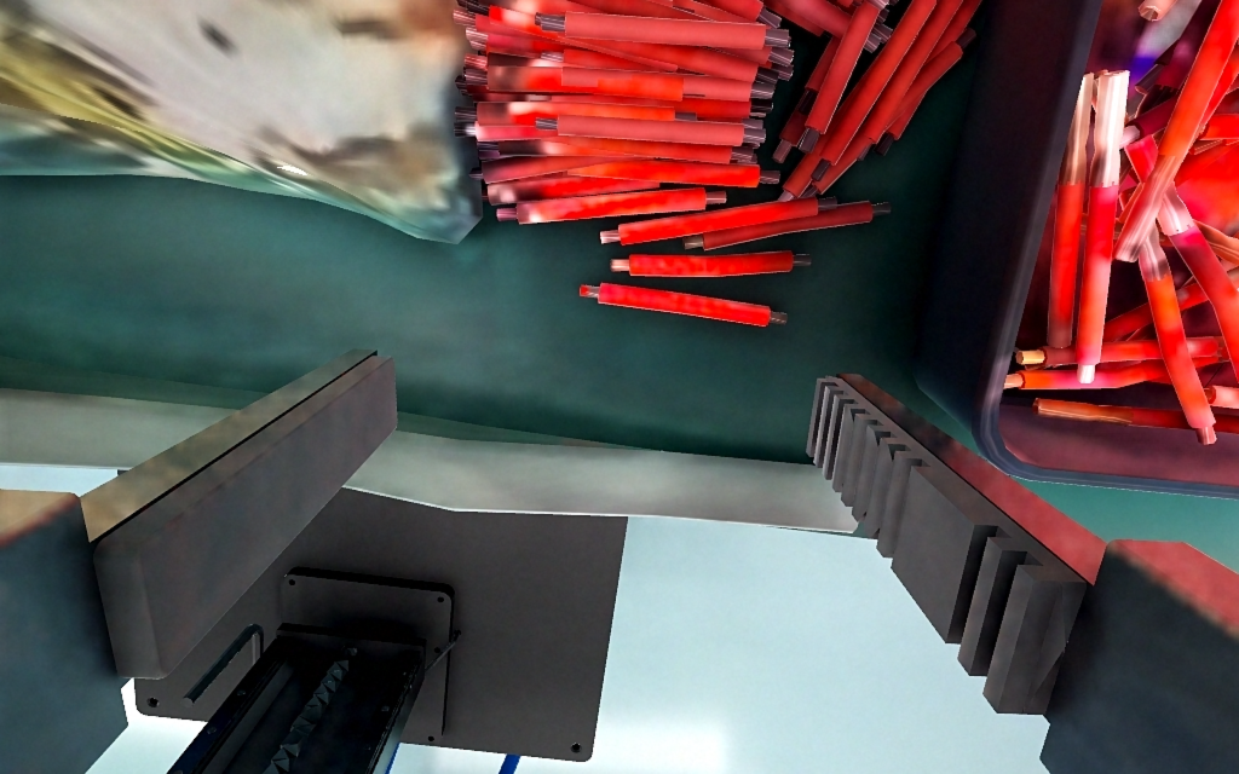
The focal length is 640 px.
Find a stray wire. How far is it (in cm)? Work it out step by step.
Position in the image: (670, 302)
Edge pixels: (579, 289), (787, 318)
Apparent span = sqrt((787 - 579)^2 + (318 - 289)^2) = 210 px
Actual span ≈ 5.4 cm
Depth = focal length * actual span / apparent span = 640 * 5.4 / 210 = 16.5 cm
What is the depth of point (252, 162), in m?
0.12
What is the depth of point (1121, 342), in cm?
14.3
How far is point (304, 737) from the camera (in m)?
0.51
